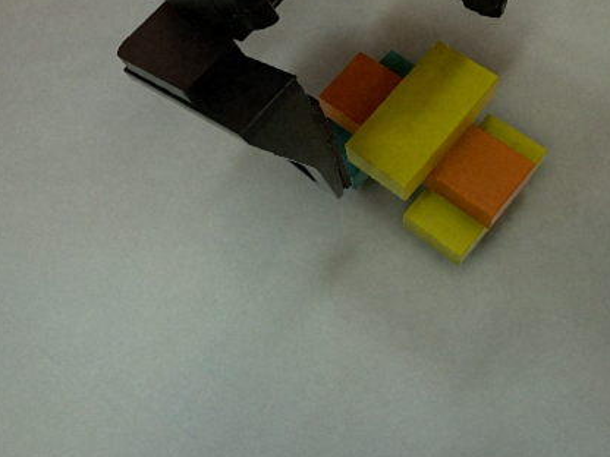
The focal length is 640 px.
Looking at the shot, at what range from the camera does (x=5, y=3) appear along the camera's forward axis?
13.97 inches

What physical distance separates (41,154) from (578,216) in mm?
251

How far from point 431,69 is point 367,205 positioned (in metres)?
0.065

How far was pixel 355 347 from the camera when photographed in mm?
262

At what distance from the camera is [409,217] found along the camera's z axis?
0.261m

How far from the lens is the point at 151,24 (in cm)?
19.7

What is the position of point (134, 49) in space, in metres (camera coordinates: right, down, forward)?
(-0.051, -0.054, 0.193)

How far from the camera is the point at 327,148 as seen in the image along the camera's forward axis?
0.640 feet

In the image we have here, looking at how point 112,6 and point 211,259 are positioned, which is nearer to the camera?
point 211,259

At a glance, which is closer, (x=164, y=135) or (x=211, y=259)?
(x=211, y=259)

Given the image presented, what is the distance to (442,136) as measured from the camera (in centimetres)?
24.0

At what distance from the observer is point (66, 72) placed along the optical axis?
0.332 m

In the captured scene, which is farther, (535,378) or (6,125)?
(6,125)

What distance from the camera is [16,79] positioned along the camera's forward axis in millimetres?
335

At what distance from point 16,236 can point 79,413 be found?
3.55 inches

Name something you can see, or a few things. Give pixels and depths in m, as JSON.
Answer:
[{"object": "yellow block", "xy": [442, 117], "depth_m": 0.242}, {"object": "orange block", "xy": [483, 180], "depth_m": 0.247}]

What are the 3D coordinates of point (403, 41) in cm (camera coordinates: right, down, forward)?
(4.8, -9.1, 30.7)

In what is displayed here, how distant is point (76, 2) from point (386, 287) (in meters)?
0.230
